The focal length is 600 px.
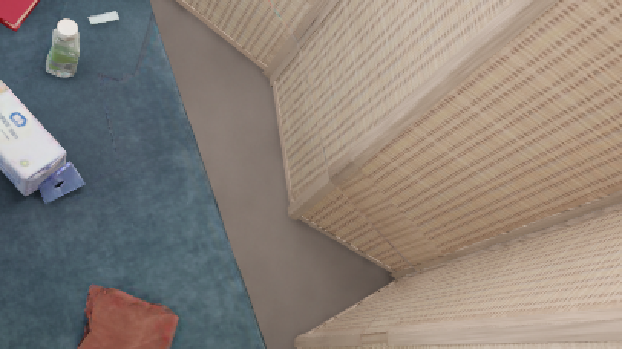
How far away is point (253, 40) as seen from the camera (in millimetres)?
2242

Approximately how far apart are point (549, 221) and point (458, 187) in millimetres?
248

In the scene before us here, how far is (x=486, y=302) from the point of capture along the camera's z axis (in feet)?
4.458

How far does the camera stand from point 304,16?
6.559ft

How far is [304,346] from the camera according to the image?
6.627ft

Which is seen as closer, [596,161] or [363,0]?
[596,161]

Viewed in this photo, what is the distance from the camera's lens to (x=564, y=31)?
112.3cm

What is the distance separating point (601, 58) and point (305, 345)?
1.304m

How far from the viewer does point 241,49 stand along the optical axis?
91.37 inches

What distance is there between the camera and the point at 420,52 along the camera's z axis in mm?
1435

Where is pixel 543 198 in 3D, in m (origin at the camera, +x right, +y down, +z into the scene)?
(0.591, 0.061, 1.543)

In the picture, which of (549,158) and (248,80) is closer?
(549,158)

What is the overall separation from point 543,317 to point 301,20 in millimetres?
1290

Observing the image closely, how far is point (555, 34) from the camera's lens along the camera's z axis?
44.75 inches

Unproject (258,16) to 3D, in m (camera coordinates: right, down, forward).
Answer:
(-0.187, -0.558, 2.118)

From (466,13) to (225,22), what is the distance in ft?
3.876

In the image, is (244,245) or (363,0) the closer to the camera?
(363,0)
